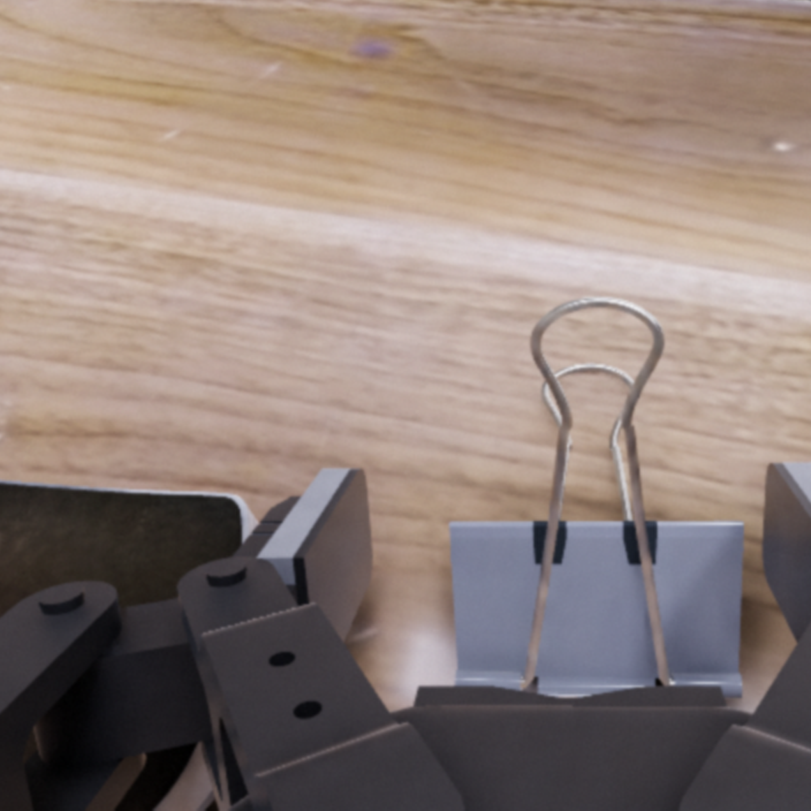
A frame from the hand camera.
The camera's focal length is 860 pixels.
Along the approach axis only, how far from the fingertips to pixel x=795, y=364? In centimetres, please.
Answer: 4.8 cm.
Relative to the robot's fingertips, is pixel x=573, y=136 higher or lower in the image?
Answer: Higher.
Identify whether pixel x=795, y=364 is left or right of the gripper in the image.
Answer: Right.
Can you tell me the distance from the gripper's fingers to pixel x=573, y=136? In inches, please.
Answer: 4.8 in.
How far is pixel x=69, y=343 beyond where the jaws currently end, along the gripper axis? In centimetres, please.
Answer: 5.8 cm.
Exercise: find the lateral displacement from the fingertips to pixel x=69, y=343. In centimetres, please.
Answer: Left: 12.1 cm.
